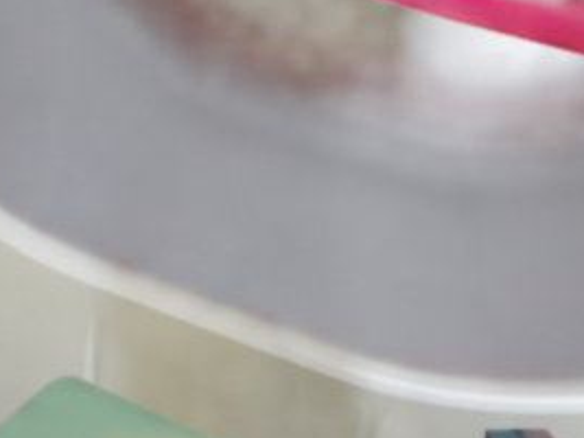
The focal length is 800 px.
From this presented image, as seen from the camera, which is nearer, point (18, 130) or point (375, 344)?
point (375, 344)

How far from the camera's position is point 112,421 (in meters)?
0.101

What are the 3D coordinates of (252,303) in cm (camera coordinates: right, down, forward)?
(-1.1, 2.3, 21.9)

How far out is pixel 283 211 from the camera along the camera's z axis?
0.859 feet

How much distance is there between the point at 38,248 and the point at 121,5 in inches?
5.49

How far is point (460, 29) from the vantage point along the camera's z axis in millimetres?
311

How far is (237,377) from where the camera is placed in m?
0.218

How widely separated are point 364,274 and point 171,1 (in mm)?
158

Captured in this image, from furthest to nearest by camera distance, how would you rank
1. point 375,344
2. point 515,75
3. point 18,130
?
point 515,75 > point 18,130 > point 375,344

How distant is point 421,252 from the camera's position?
10.04 inches

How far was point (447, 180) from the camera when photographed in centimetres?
30.1

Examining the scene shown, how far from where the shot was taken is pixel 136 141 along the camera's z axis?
0.277 meters

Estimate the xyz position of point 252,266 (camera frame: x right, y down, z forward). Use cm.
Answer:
(-1.2, 1.4, 23.3)

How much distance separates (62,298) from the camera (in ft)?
0.742

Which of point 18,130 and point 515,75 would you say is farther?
point 515,75

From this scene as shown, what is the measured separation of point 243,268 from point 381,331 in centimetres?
4.4

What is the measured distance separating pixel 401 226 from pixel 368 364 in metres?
0.072

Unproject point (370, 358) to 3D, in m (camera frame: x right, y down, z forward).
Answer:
(0.021, 0.037, 0.209)

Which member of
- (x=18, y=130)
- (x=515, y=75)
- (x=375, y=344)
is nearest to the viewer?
(x=375, y=344)

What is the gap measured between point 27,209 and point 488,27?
0.141 m

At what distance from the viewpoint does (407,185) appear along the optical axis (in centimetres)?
29.4

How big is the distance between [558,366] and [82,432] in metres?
0.139
